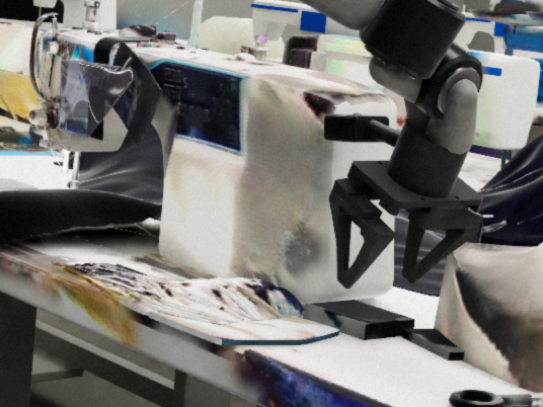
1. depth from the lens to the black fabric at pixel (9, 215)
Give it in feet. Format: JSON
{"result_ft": 4.8}
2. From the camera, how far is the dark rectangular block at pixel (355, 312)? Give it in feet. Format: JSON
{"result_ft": 4.1}
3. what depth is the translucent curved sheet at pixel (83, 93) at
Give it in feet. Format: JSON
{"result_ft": 5.1}
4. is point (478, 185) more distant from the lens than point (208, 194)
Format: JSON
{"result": true}
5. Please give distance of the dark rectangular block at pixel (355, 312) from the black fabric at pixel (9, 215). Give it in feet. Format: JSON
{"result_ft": 1.3}
